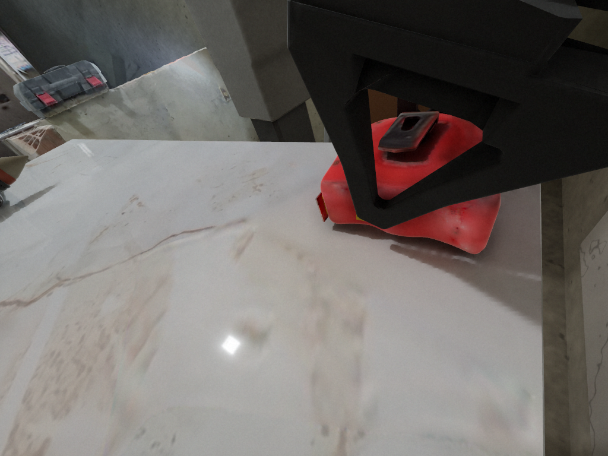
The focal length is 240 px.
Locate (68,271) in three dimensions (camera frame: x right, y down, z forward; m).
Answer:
(-0.176, 0.033, 0.178)

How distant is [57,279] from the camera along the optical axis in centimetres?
17.5

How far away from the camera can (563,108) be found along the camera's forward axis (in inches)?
1.42

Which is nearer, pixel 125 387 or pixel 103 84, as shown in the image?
pixel 125 387

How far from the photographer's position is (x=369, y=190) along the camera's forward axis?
89 millimetres

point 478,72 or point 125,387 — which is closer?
point 478,72

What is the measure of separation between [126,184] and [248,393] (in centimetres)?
27.8

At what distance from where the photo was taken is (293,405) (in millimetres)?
82

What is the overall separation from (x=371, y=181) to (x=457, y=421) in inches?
3.05

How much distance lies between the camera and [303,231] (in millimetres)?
140

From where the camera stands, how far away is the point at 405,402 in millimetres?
75

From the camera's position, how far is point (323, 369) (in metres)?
0.087

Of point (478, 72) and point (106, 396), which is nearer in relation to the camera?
point (478, 72)

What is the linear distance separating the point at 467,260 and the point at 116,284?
0.197 m

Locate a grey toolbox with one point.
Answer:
(62, 97)

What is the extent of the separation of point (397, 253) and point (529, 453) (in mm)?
70

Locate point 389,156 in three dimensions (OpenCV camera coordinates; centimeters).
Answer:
(3.8, -3.2, 10.6)

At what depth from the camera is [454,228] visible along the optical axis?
0.094 m
